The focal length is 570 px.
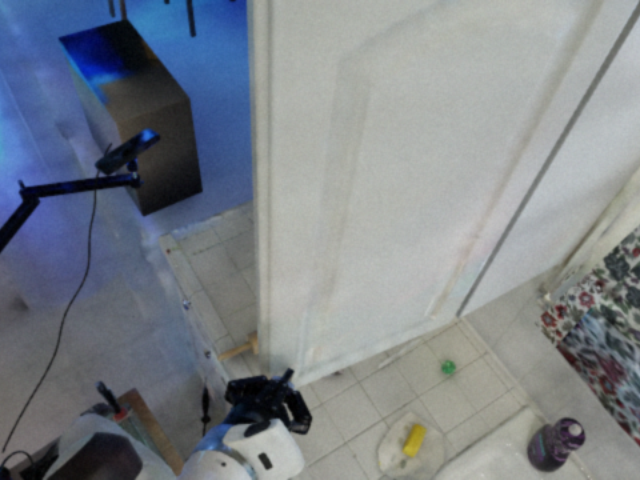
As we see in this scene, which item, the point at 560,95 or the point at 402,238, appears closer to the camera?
the point at 560,95

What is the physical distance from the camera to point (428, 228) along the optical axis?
681 millimetres

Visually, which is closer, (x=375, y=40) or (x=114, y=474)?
(x=375, y=40)

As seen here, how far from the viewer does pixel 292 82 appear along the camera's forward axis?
0.40 metres

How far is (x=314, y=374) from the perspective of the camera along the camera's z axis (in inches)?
36.13

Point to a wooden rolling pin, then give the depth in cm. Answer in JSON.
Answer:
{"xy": [255, 347], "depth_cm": 144.3}

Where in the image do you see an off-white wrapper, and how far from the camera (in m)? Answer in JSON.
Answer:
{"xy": [428, 451], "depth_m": 1.373}

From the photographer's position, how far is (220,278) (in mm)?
1606

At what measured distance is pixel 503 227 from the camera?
0.78m

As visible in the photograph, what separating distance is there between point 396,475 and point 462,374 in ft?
1.07

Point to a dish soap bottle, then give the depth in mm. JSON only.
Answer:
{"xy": [554, 451], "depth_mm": 1263}

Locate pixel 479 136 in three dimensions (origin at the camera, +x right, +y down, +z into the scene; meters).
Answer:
(0.160, -0.104, 0.566)

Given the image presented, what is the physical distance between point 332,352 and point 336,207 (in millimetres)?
377

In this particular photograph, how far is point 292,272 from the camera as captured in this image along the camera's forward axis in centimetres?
61.8

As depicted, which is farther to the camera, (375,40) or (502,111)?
(502,111)

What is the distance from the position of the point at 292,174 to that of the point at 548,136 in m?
0.32

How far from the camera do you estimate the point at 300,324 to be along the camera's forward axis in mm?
738

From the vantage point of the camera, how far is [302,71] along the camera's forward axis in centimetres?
39.5

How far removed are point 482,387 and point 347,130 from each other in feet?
3.89

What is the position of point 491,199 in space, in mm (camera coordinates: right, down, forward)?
(216, -51, 709)
